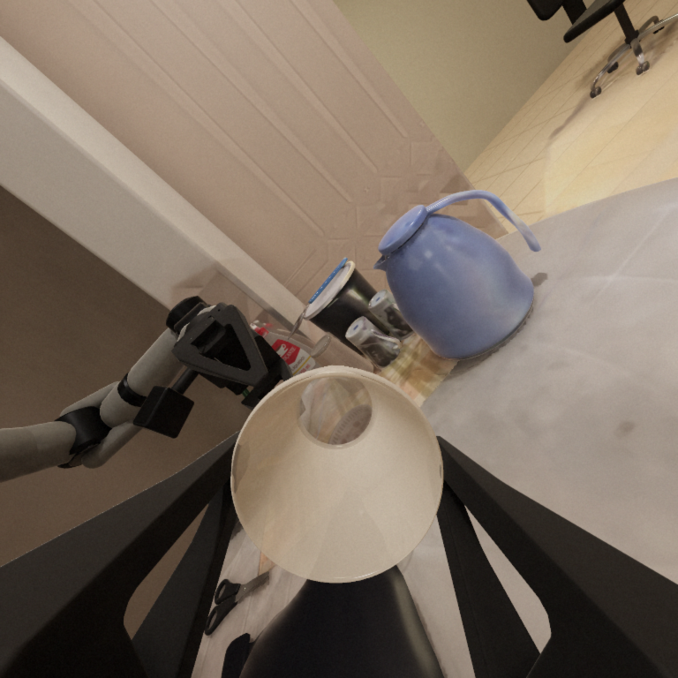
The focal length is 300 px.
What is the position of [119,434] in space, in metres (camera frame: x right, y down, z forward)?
(-0.357, 0.156, 0.484)

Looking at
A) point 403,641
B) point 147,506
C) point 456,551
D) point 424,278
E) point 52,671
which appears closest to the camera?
point 52,671

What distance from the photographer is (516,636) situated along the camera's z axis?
7.4 cm

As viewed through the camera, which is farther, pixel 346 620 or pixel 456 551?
pixel 346 620

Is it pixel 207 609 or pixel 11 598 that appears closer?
pixel 11 598

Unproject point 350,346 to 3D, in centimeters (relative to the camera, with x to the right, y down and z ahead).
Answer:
(2.4, 1.5, 59.3)

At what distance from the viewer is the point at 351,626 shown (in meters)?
0.205

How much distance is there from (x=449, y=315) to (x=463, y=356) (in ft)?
0.211

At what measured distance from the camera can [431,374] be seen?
40.1cm

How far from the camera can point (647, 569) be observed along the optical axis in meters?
0.048

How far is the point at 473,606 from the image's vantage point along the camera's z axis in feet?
0.255

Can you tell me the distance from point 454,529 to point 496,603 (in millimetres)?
18

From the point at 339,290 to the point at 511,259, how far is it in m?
0.266

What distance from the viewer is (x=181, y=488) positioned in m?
0.069

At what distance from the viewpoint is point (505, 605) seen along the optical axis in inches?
3.07

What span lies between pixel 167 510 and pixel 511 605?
89 millimetres

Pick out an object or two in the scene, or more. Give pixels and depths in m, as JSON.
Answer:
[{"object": "lavender blue thermos jug", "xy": [461, 303], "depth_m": 0.318}, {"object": "black handled scissors", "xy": [227, 596], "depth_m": 0.422}, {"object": "translucent beige cup", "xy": [298, 468], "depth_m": 0.148}]

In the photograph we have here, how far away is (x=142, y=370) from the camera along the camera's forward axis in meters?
0.456
